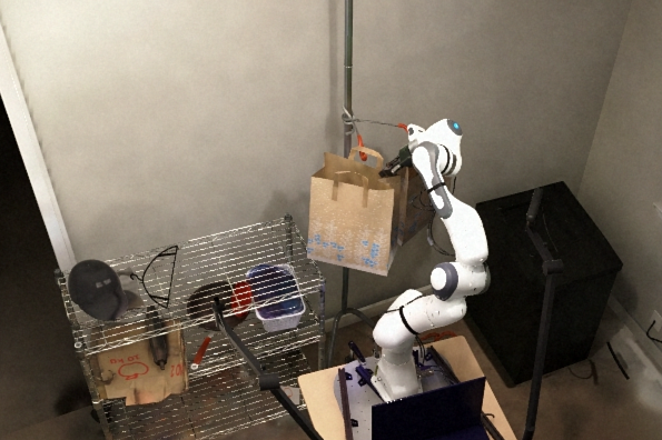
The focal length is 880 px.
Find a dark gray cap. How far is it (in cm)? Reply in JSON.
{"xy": [105, 302], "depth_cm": 312.1}
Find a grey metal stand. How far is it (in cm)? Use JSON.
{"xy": [348, 67], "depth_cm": 313.8}
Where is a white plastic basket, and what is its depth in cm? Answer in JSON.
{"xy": [284, 323], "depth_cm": 352.8}
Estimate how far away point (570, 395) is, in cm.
430.9
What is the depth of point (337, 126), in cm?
352.4
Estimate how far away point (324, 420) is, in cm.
323.0
